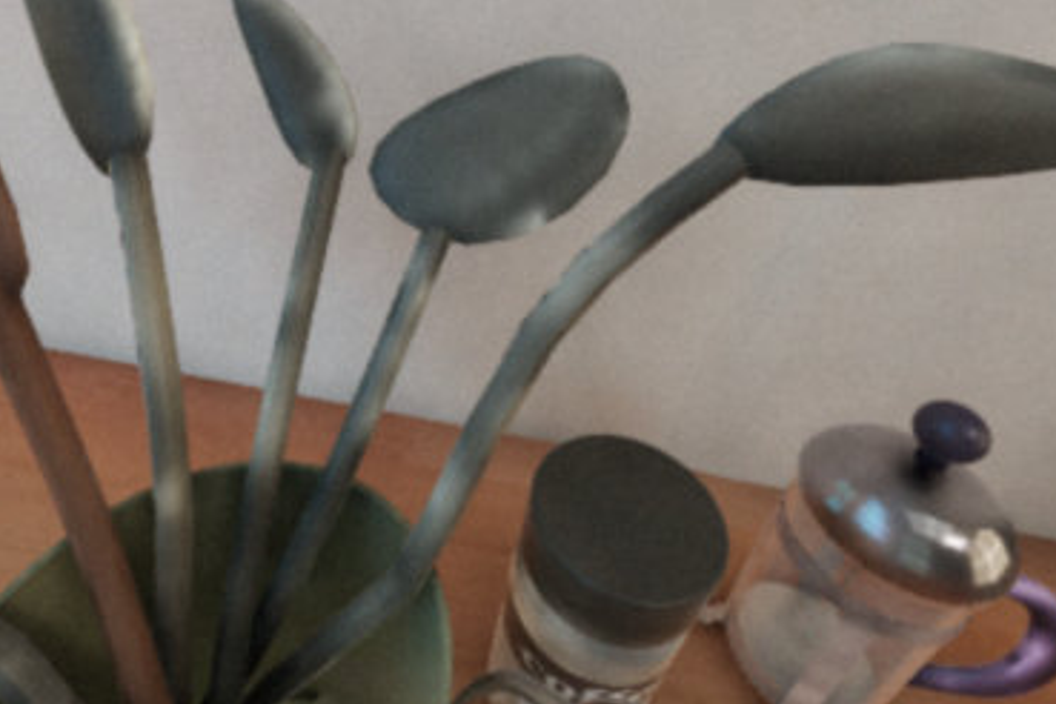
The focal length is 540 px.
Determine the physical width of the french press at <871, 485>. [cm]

6.1

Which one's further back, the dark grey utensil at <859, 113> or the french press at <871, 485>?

french press

